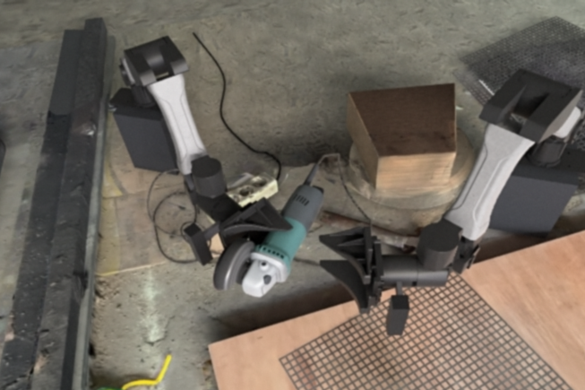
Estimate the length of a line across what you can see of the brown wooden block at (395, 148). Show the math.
Real size ≈ 31.3 cm
Edge pixels: (349, 153), (471, 142)
Size in the image = √((471 − 349)² + (153 − 142)²) = 122 px
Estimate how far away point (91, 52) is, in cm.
164.0
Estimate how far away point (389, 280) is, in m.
0.783
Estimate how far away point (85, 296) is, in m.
1.077
